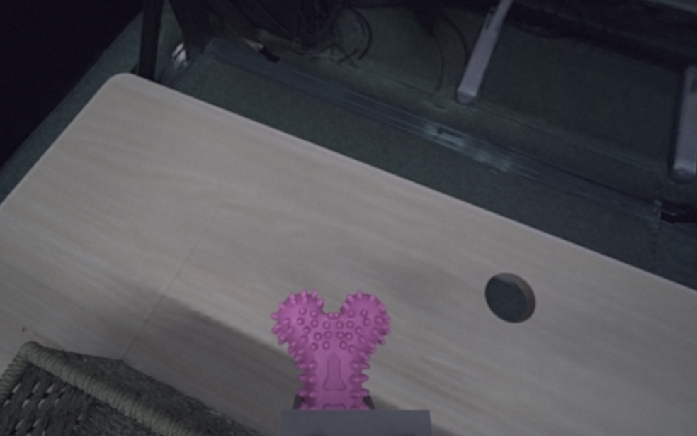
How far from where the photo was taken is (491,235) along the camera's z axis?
382 millimetres

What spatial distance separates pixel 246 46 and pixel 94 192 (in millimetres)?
1115

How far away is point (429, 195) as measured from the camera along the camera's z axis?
395mm

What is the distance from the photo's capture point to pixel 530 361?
33.7 centimetres

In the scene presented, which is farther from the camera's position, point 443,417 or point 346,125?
point 346,125

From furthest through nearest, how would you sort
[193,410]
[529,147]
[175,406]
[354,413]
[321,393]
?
1. [529,147]
2. [193,410]
3. [175,406]
4. [321,393]
5. [354,413]

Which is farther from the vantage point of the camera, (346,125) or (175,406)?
(346,125)

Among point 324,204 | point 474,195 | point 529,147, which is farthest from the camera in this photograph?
point 529,147

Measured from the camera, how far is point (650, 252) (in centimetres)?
108.8

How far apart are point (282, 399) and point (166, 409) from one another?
11.3 centimetres

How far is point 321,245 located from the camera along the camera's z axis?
0.363m

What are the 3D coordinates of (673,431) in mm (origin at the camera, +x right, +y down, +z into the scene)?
(283, 188, 326)

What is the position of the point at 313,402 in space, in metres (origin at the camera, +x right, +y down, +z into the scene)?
(-0.017, 0.083, 0.151)

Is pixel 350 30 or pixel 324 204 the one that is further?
pixel 350 30

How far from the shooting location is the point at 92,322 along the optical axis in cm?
31.5

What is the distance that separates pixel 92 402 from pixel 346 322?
0.928 feet

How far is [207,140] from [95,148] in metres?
0.135

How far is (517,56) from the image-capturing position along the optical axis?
1.353 m

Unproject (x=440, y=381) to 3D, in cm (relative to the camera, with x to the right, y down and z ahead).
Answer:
(8.3, 15.2, 32.4)

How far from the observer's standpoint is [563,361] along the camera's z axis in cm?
34.0

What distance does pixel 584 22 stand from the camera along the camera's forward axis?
4.743 feet

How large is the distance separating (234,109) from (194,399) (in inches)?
41.89

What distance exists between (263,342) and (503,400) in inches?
8.96
